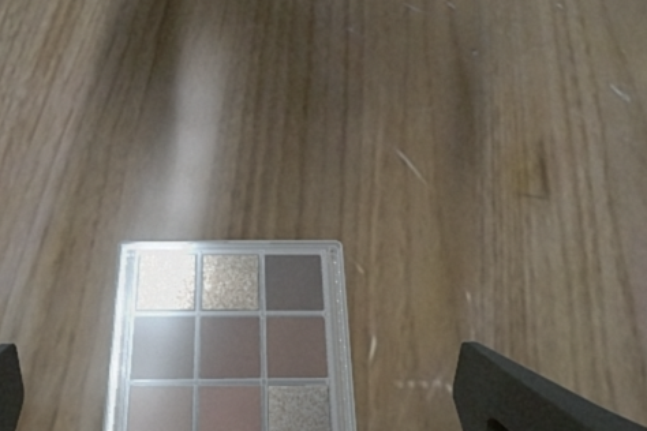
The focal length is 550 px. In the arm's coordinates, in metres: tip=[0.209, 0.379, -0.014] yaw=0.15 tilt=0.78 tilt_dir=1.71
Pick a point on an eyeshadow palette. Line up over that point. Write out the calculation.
Eyeshadow palette: pixel (208, 362)
Where the gripper would land: (237, 376)
Gap right in the picture ≈ -0.008 m
Gap up in the picture ≈ 0.003 m
Picture right, in the arm's axes = (cos(yaw), sin(yaw)) = (cos(0.15), sin(0.15)) = (0.989, 0.149)
Picture up, in the arm's axes = (-sin(yaw), cos(yaw)) = (-0.149, 0.989)
Move = gap right × picture right + gap up × picture up = -0.008 × (0.989, 0.149) + 0.003 × (-0.149, 0.989) = (-0.008, 0.002) m
Goal = tip + move = (0.209, 0.379) + (-0.008, 0.002) = (0.201, 0.381) m
Length of the move = √((-0.008)² + 0.002²) = 0.008 m
Already lined up (within 0.02 m)? 0.008 < 0.02, so yes
